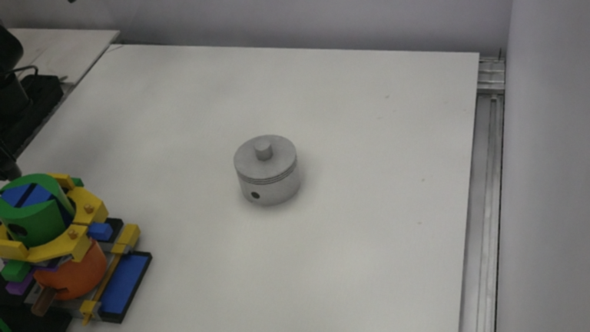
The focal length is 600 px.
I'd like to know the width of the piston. 8.3 centimeters.
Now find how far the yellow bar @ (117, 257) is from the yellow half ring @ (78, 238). 11.9 centimeters.
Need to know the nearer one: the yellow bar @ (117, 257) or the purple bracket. The purple bracket.
